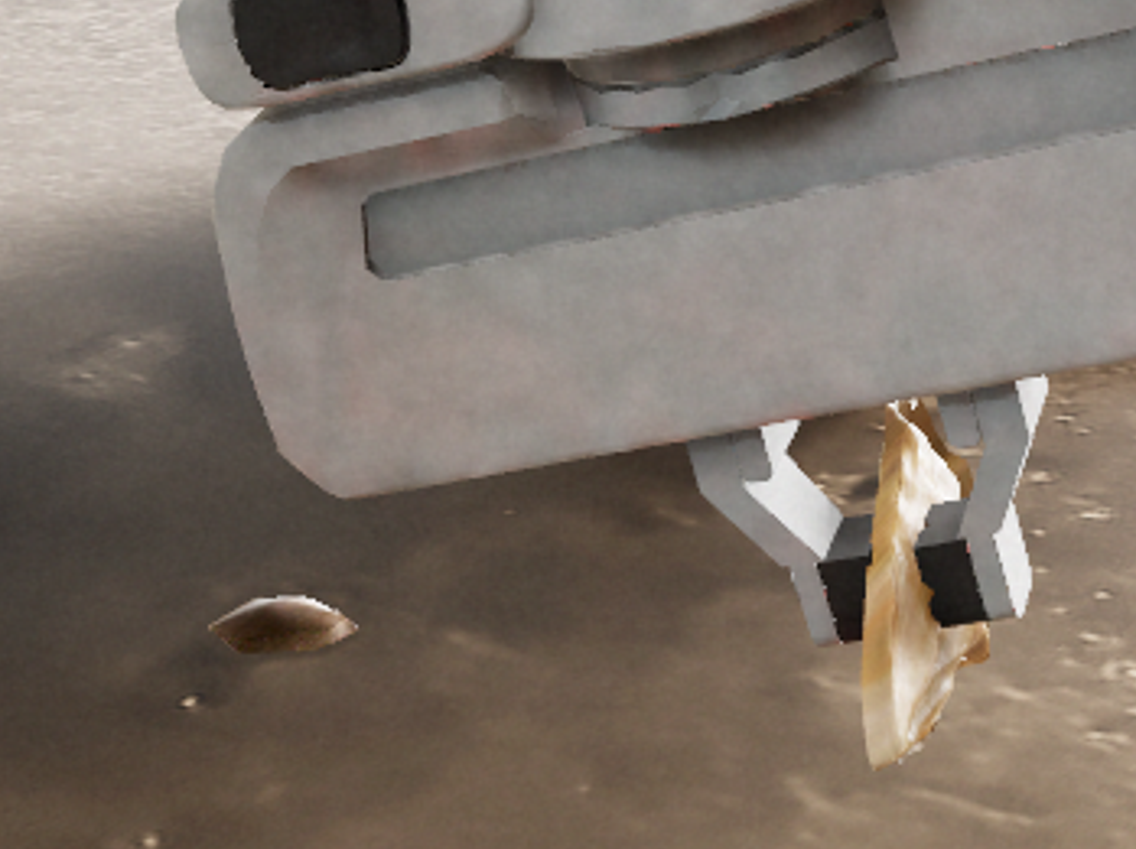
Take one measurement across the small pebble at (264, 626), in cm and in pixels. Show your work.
Real size ≈ 3.2 cm
Endpoints: (209, 626), (358, 626)
Size in pixels = 358 - 209 = 149 px
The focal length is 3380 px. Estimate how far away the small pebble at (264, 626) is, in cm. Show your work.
Distance = focal length * real size / size in pixels = 3380 * 3.2 / 149 = 72.6 cm
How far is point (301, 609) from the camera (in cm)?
70.9
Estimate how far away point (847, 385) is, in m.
0.556
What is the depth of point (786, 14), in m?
0.519
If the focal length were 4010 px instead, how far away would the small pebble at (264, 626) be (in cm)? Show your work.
Distance = focal length * real size / size in pixels = 4010 * 3.2 / 149 = 86.1 cm
